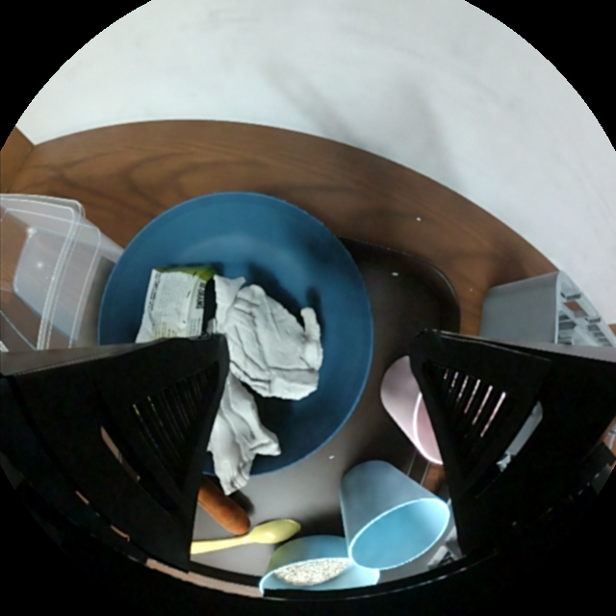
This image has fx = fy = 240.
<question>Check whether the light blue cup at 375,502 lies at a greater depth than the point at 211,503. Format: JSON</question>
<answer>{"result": false}</answer>
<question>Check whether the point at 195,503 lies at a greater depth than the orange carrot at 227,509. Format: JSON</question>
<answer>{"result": false}</answer>
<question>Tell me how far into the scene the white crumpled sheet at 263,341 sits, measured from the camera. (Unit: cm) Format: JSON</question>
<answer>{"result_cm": 15.7}</answer>
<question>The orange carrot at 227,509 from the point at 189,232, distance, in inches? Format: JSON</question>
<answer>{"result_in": 9.5}</answer>
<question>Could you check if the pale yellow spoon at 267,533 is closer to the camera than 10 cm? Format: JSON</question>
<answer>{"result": false}</answer>
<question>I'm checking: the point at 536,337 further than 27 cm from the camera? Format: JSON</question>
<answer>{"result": false}</answer>
